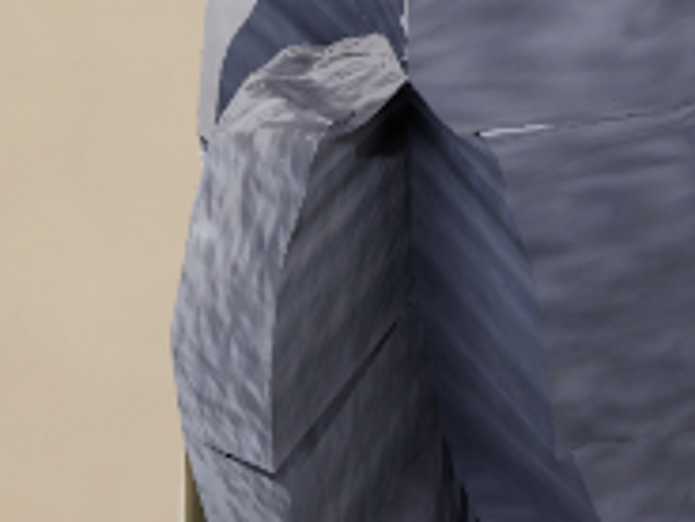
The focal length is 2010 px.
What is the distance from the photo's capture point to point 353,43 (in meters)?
0.12

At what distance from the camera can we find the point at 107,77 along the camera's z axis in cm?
24.8

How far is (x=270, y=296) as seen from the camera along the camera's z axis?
11.7cm

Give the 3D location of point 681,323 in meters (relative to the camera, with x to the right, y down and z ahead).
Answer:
(0.019, 0.004, 0.118)

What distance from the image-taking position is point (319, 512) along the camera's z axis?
125mm

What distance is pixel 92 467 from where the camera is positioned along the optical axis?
266 millimetres

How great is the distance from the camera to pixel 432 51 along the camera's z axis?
4.61 inches

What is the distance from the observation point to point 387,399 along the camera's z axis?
0.13 metres

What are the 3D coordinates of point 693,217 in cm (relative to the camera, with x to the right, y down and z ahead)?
(2.0, -0.2, 11.6)

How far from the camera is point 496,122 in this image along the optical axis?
115 millimetres

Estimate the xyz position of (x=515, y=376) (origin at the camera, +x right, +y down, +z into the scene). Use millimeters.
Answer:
(10, 7, 123)

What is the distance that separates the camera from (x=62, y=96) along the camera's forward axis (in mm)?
248

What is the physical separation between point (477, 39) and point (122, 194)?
141 mm

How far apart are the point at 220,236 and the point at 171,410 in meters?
0.15

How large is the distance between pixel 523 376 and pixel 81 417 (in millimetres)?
149
